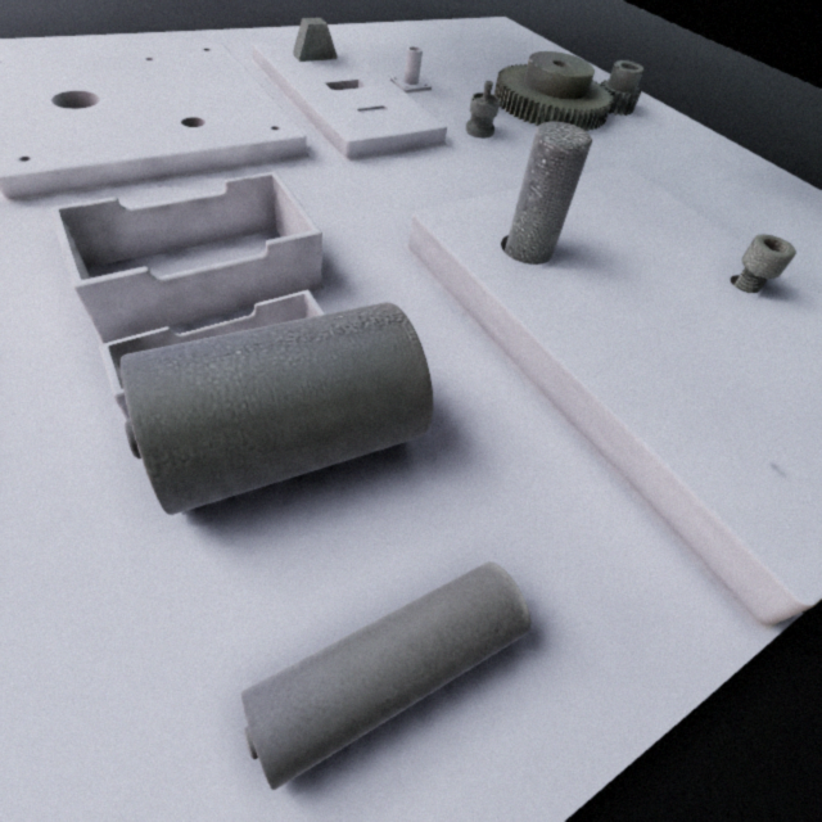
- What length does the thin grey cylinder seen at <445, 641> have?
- I'd put the thin grey cylinder seen at <445, 641> at 0.051 m.
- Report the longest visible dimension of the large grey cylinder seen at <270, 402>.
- About 0.058 m, I think.
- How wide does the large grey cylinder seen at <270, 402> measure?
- The large grey cylinder seen at <270, 402>: about 0.032 m.
